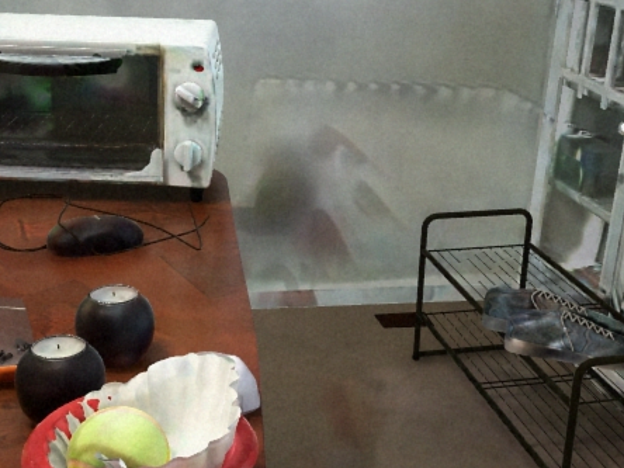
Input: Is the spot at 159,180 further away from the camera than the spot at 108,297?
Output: Yes
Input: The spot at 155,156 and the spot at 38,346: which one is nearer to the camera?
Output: The spot at 38,346
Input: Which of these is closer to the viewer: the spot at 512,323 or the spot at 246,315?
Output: The spot at 246,315
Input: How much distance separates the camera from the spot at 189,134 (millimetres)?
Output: 1196 millimeters
